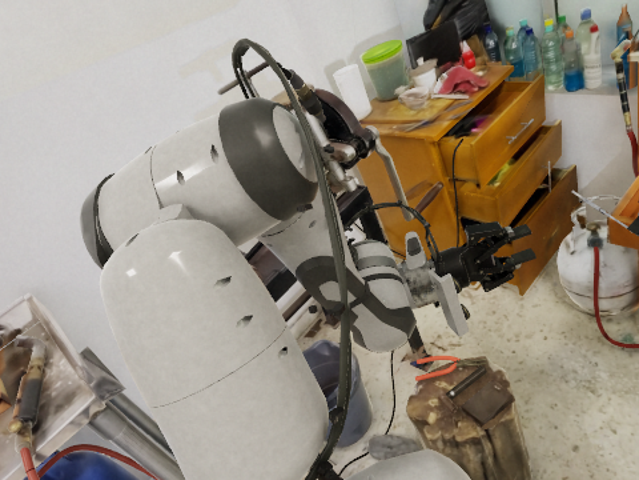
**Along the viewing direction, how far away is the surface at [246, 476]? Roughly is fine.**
0.3 m

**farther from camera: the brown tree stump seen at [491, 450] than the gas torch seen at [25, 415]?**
yes

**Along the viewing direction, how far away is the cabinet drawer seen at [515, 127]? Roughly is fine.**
1.5 m

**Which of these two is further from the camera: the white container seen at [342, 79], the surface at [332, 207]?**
the white container seen at [342, 79]

